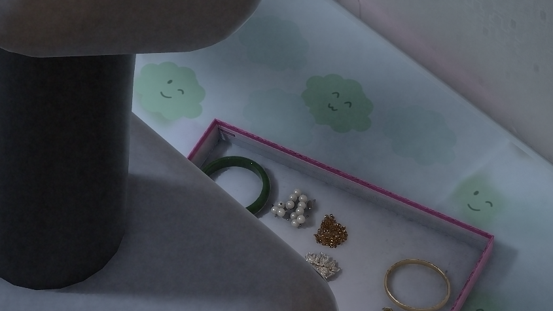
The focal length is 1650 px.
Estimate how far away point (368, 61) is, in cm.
174.8
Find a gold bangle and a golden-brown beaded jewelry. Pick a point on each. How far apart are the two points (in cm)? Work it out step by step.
Gold bangle: at (425, 310), depth ≈ 157.1 cm
Golden-brown beaded jewelry: at (328, 220), depth ≈ 163.3 cm
Difference in the image plane ≈ 12.6 cm
Depth difference = 163.3 - 157.1 = 6.2 cm
Straight-line distance = sqrt(difference in the image plane^2 + depth difference^2) = sqrt(12.6^2 + 6.2^2) = 14.0 cm
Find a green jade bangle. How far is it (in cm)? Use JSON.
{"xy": [264, 179], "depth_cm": 164.9}
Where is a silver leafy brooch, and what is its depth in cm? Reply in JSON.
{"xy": [308, 257], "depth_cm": 160.8}
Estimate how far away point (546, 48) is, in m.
1.553
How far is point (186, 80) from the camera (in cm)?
174.0
